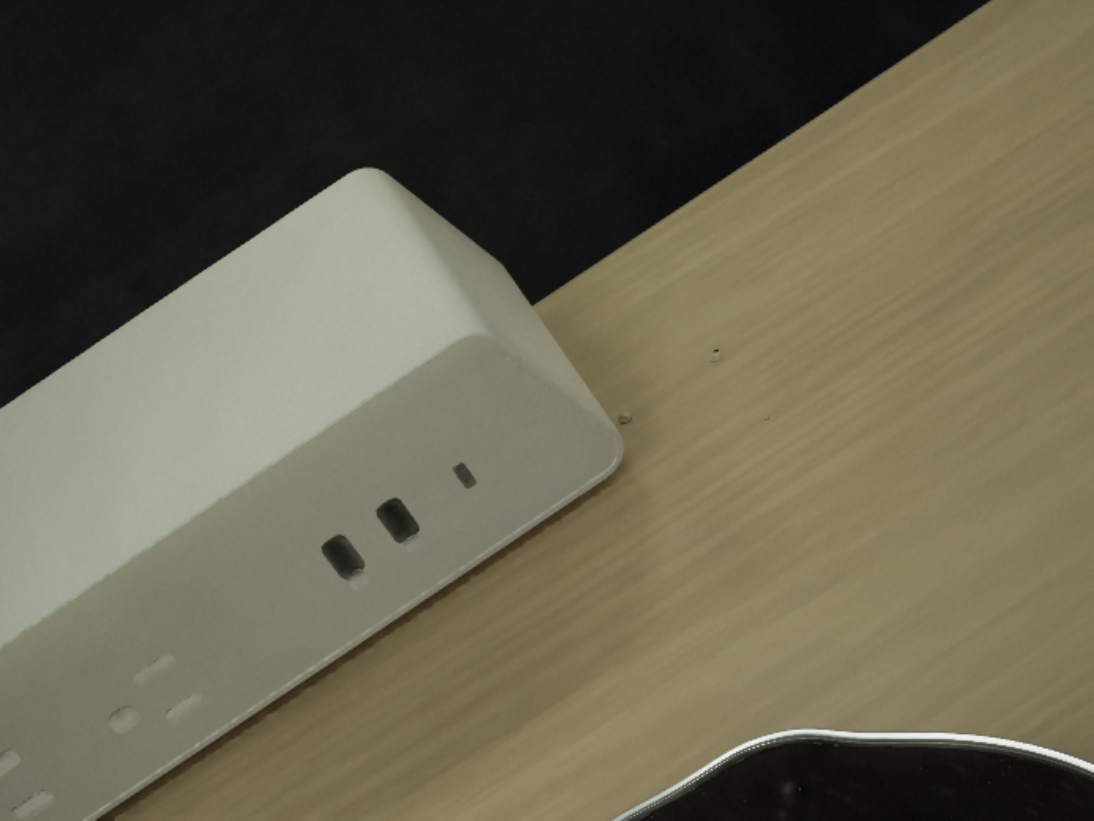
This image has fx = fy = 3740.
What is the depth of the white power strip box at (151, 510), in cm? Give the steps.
Actual size ~ 9.0 cm
Edge pixels: (57, 370), (278, 698)
Apparent size = sqrt((278 - 57)**2 + (698 - 370)**2) = 396 px
Depth = focal length * actual size / apparent size = 3740 * 9.0 / 396 = 85.0 cm
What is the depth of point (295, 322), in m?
0.800
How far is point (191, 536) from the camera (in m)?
0.774
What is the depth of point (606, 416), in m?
0.796
